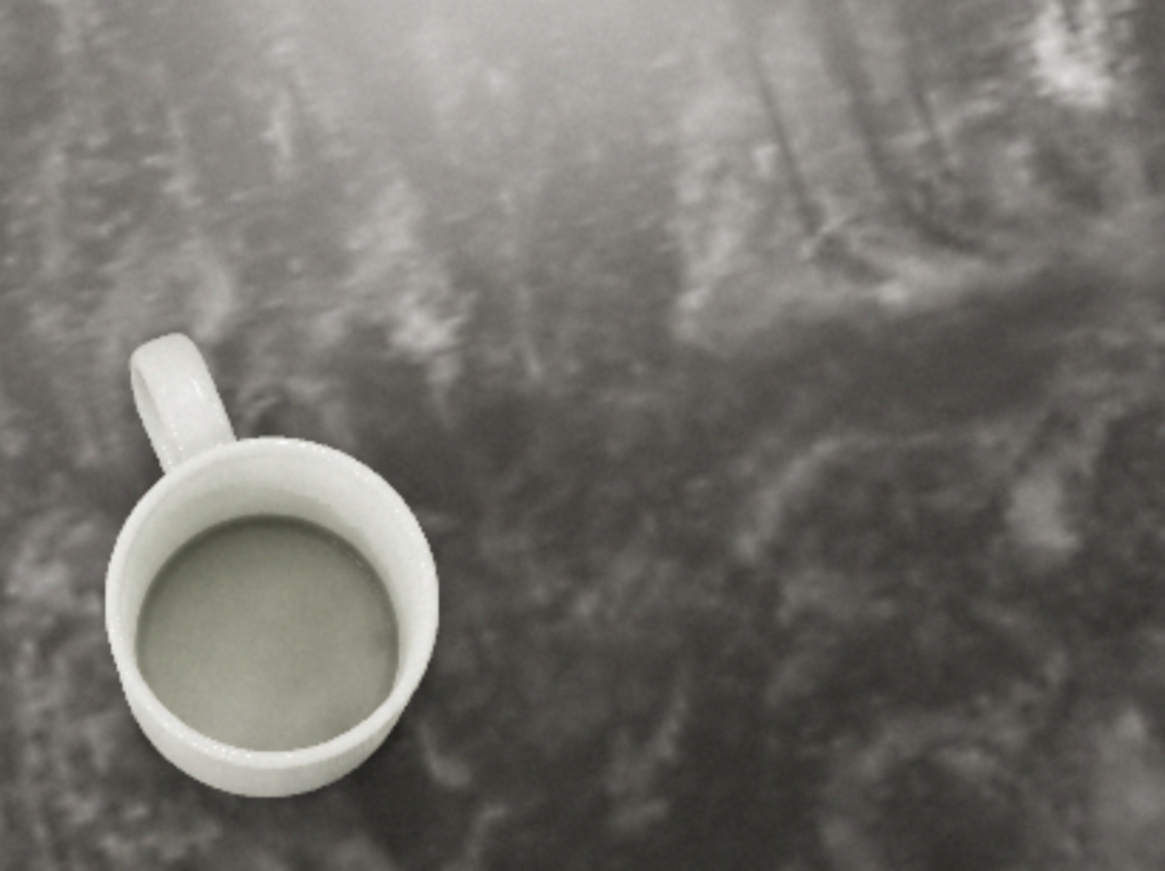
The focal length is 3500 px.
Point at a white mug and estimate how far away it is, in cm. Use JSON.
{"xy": [303, 684], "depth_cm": 94.7}
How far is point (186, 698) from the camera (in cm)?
94.6
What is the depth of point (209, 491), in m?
0.902
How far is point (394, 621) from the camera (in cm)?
94.9
